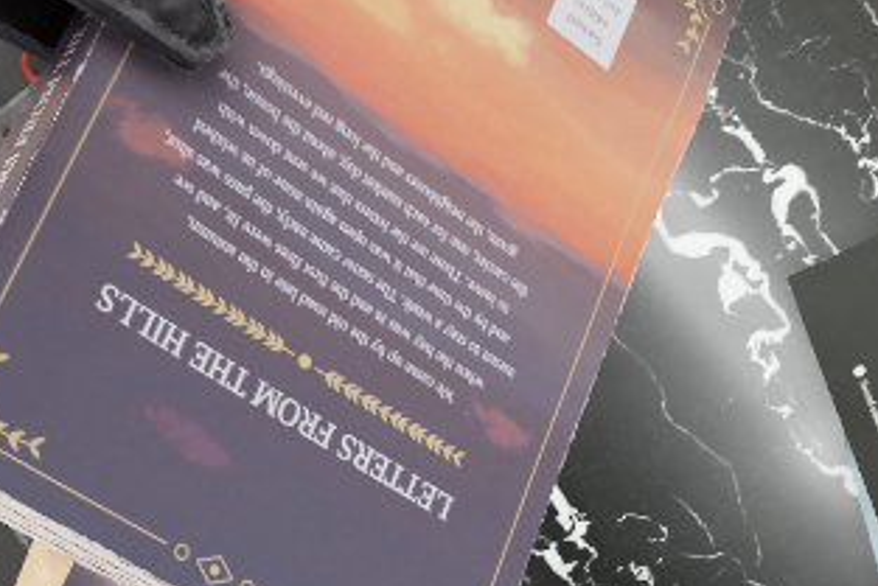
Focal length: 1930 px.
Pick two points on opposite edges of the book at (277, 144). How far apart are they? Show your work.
Physical size: about 14.8 cm
Endpoints: (64, 30), (616, 325)
Apparent size = sqrt((616 - 64)^2 + (325 - 30)^2) = 626 px
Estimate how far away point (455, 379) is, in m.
0.445
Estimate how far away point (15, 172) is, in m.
0.383
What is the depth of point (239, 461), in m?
0.405
